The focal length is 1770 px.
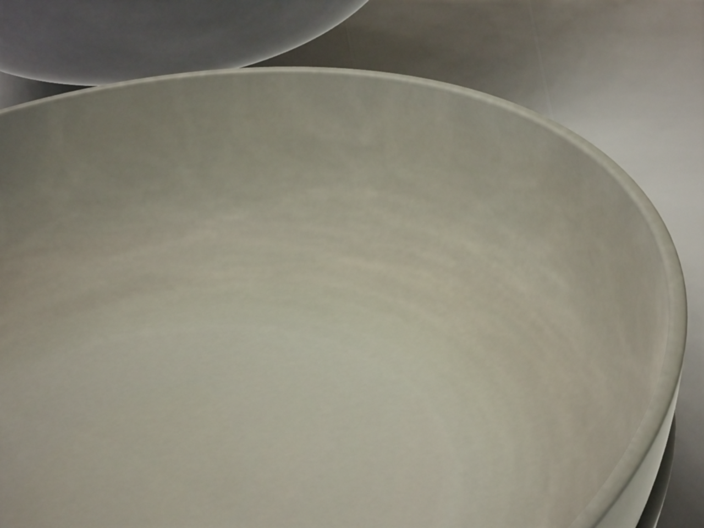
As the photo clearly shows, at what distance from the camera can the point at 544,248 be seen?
1.169ft

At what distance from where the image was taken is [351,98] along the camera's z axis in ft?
1.274

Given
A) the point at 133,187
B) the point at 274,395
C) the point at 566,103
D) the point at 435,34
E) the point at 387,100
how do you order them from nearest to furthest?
the point at 274,395 → the point at 387,100 → the point at 133,187 → the point at 566,103 → the point at 435,34

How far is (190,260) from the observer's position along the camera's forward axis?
0.402 m

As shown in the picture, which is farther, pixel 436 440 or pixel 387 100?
pixel 387 100

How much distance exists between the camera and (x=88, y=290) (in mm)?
401

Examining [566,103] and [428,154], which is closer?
[428,154]

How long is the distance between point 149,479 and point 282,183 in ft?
0.286

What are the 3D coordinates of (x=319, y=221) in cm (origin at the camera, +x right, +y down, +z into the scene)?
(-0.7, -0.9, 39.6)

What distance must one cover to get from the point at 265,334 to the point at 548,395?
7.0 centimetres

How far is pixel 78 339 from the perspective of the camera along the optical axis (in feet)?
1.277

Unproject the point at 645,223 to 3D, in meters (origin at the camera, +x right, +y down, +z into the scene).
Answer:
(0.052, -0.007, 0.315)

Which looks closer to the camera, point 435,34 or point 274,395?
point 274,395

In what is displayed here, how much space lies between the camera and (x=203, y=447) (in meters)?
0.348

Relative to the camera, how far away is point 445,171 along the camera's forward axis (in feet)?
1.241

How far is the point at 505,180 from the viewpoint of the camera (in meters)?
0.365

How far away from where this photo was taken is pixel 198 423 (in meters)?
0.355

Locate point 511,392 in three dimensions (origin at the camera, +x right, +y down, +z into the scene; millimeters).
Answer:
(31, 25, 342)

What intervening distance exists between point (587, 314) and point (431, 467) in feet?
0.140

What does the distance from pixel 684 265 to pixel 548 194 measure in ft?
0.271

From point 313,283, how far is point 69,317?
0.056 m

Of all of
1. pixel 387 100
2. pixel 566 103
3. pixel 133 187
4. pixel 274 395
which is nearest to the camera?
pixel 274 395

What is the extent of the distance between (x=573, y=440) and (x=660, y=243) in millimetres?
41
